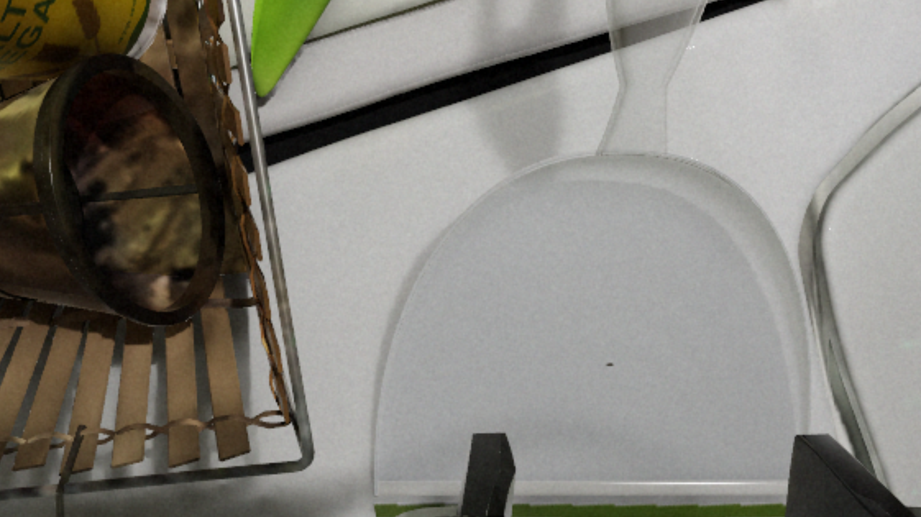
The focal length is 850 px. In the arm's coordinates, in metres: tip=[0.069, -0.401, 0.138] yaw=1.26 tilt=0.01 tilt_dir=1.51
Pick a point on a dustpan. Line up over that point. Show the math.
Dustpan: pixel (534, 332)
Spot straight below the gripper: (565, 265)
Error right in the picture ≈ -0.012 m
Error up in the picture ≈ -0.030 m
Picture right, in the arm's axes = (cos(yaw), sin(yaw)) = (cos(1.26), sin(1.26)) = (0.306, 0.952)
Picture up, in the arm's axes = (-sin(yaw), cos(yaw)) = (-0.952, 0.306)
Move = error right × picture right + error up × picture up = -0.012 × (0.306, 0.952) + (-0.030) × (-0.952, 0.306) = (0.025, -0.021) m
New position = tip + move = (0.069, -0.401) + (0.025, -0.021) = (0.094, -0.422) m
Length of the move = √(0.025² + (-0.021)²) = 0.033 m
Lined up before the move (within 0.02 m)? 0.033 ≥ 0.02, so no
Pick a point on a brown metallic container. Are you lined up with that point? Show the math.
Brown metallic container: pixel (84, 186)
Spot straight below the gripper: (565, 265)
Error right in the picture ≈ -0.184 m
Error up in the picture ≈ 0.036 m
Picture right, in the arm's axes = (cos(yaw), sin(yaw)) = (cos(1.26), sin(1.26)) = (0.306, 0.952)
Picture up, in the arm's axes = (-sin(yaw), cos(yaw)) = (-0.952, 0.306)
Move = error right × picture right + error up × picture up = -0.184 × (0.306, 0.952) + 0.036 × (-0.952, 0.306) = (-0.091, -0.164) m
New position = tip + move = (0.069, -0.401) + (-0.091, -0.164) = (-0.022, -0.565) m
Length of the move = √((-0.091)² + (-0.164)²) = 0.188 m
Lined up (within 0.02 m)? 0.188 ≥ 0.02, so no
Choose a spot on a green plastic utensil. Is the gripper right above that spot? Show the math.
Green plastic utensil: pixel (301, 2)
Spot straight below the gripper: (565, 265)
Error right in the picture ≈ -0.102 m
Error up in the picture ≈ 0.101 m
Picture right, in the arm's axes = (cos(yaw), sin(yaw)) = (cos(1.26), sin(1.26)) = (0.306, 0.952)
Picture up, in the arm's axes = (-sin(yaw), cos(yaw)) = (-0.952, 0.306)
Move = error right × picture right + error up × picture up = -0.102 × (0.306, 0.952) + 0.101 × (-0.952, 0.306) = (-0.127, -0.066) m
New position = tip + move = (0.069, -0.401) + (-0.127, -0.066) = (-0.058, -0.467) m
Length of the move = √((-0.127)² + (-0.066)²) = 0.143 m
Lined up (within 0.02 m)? 0.143 ≥ 0.02, so no
